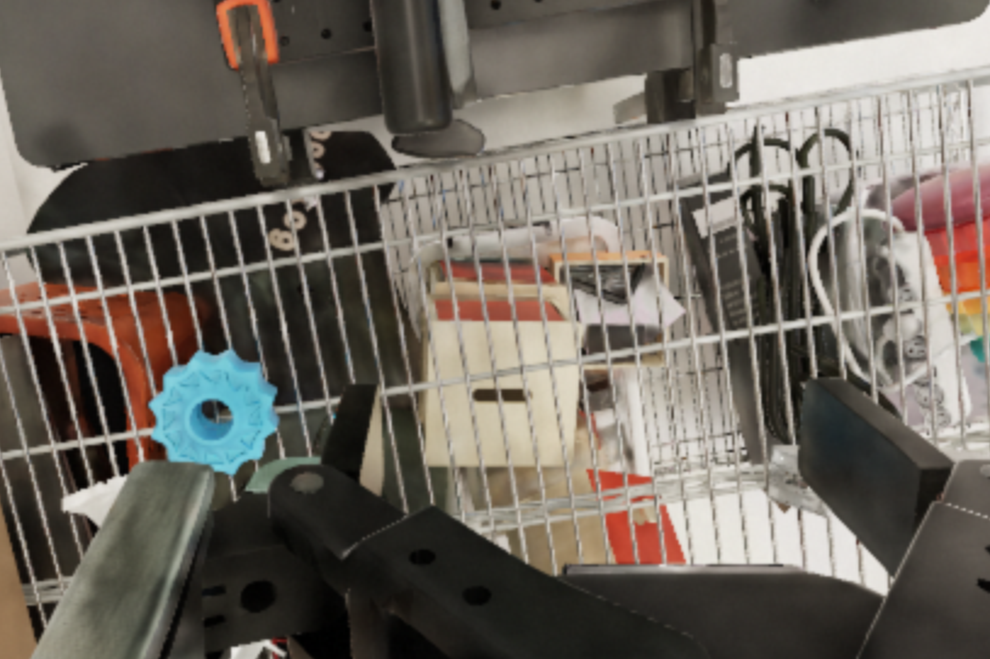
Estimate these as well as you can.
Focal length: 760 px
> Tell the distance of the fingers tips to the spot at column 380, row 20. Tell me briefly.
Distance is 30.4 centimetres.
